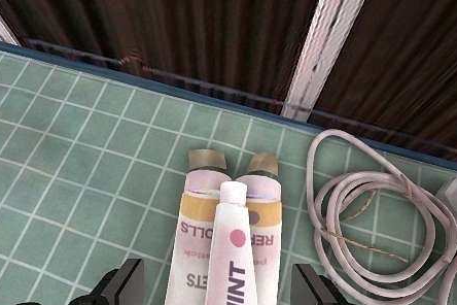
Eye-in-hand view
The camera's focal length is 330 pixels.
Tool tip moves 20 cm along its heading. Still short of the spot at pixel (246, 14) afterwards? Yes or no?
Yes

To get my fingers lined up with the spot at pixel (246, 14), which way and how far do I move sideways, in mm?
40 mm to the right.

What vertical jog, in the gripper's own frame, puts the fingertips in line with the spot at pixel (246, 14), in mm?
The gripper should go 237 mm up.

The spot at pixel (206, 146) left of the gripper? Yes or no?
Yes

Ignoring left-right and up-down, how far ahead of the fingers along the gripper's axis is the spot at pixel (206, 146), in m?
0.236 m from the fingertips.

